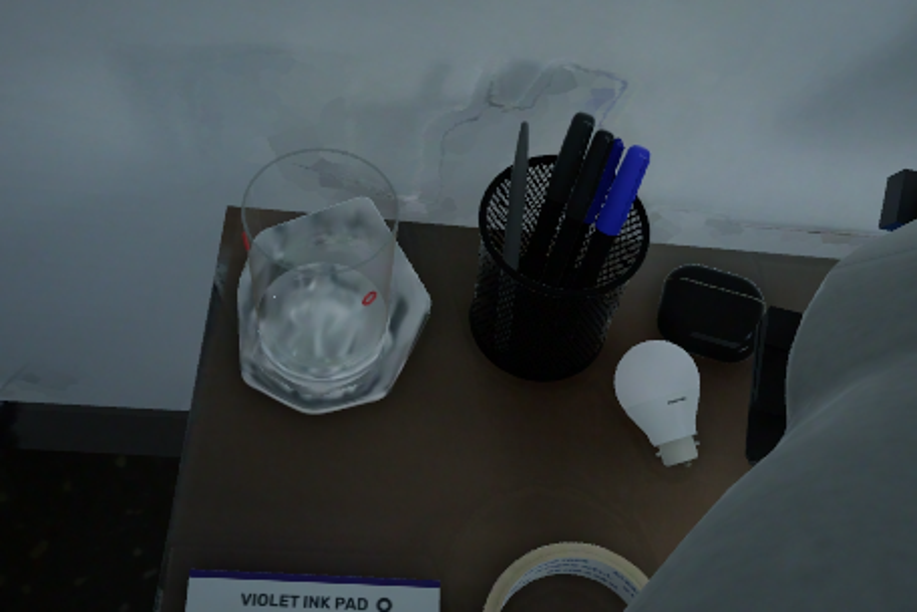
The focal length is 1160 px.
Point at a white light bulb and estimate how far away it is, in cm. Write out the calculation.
Location: (668, 393)
Endpoints: (619, 403), (697, 403)
Apparent size = 697 - 619 = 78 px
Real size ~ 4.1 cm
Depth = focal length * real size / apparent size = 1160 * 4.1 / 78 = 61.0 cm
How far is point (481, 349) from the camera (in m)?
0.64
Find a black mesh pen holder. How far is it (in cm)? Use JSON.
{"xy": [574, 363], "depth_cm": 63.4}
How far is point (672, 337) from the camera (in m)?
0.65
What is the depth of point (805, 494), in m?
0.18
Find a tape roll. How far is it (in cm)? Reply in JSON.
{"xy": [556, 560], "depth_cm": 56.4}
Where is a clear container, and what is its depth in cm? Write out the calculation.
Location: (330, 313)
Endpoints: (249, 268), (392, 268)
Apparent size = 392 - 249 = 143 px
Real size ~ 6.6 cm
Depth = focal length * real size / apparent size = 1160 * 6.6 / 143 = 53.5 cm
